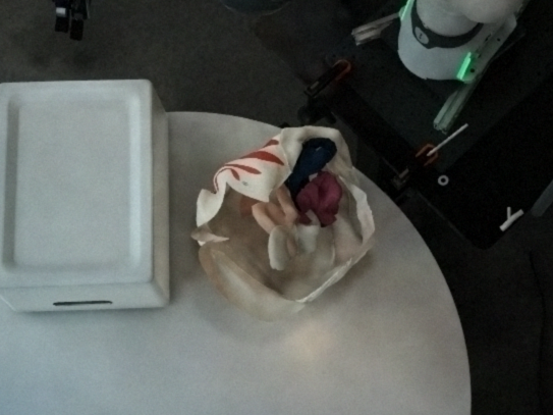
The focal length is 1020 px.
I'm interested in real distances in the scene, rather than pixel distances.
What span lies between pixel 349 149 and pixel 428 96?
81.7 cm

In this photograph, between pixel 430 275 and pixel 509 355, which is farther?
pixel 509 355

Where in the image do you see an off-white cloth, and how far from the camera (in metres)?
(277, 256), 1.636 metres

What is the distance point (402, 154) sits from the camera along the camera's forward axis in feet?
6.009

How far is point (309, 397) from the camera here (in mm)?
1736

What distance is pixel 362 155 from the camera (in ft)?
7.100

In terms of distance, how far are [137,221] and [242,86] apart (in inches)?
43.96

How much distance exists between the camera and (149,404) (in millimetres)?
1733

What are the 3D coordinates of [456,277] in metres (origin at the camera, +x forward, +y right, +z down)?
(2.556, 0.452, 0.176)

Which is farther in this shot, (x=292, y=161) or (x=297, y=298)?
(x=297, y=298)

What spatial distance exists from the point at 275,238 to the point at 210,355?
0.865 ft

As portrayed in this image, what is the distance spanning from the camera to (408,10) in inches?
70.22

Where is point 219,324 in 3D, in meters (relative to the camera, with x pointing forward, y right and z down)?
(1.775, -0.099, 0.204)

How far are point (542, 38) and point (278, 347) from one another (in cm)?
74.7

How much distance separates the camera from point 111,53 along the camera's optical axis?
9.012 ft

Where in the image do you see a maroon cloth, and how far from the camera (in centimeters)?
(325,198), 168.8 centimeters

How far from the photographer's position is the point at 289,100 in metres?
2.704

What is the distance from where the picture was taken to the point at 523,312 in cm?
252.9

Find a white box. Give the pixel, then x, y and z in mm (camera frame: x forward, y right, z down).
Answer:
(67, 242), at (1662, -339, 56)

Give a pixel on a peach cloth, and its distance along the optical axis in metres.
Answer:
(266, 214), 1.661 metres

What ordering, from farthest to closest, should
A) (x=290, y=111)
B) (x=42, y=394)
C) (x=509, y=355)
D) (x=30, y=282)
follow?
(x=290, y=111) → (x=509, y=355) → (x=42, y=394) → (x=30, y=282)
